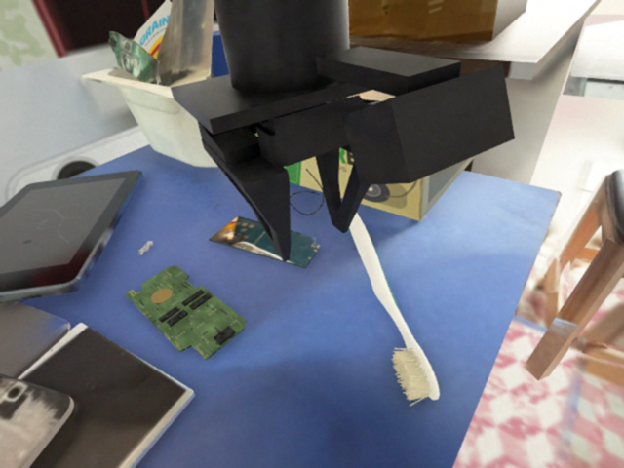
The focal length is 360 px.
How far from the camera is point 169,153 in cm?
45.3

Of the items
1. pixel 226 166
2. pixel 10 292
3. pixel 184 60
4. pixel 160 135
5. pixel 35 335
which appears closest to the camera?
pixel 226 166

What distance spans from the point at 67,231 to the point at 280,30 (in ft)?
0.923

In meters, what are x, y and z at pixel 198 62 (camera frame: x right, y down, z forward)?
(-0.112, -0.169, 0.352)

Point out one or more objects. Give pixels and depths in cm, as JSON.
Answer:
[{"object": "black tablet", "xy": [49, 215], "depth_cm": 34.1}, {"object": "green circuit board", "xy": [214, 322], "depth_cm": 23.9}, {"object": "stool", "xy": [557, 334], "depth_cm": 92.7}]

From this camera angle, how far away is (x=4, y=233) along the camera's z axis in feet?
1.049

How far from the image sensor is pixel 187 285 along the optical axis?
26.9 cm

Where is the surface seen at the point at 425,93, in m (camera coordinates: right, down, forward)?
(0.030, -0.037, 0.093)

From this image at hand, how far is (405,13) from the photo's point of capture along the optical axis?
0.475 meters

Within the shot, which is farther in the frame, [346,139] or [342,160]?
[342,160]

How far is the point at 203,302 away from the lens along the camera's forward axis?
25.3cm

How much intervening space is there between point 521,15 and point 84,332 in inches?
29.09

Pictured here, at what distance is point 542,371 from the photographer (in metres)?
0.981

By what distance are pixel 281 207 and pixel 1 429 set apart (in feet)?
0.578

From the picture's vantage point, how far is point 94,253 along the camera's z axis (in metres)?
0.286

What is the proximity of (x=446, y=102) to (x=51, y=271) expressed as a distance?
0.972ft

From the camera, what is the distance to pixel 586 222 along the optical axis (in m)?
1.092

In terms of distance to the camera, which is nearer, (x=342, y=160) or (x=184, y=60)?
(x=342, y=160)
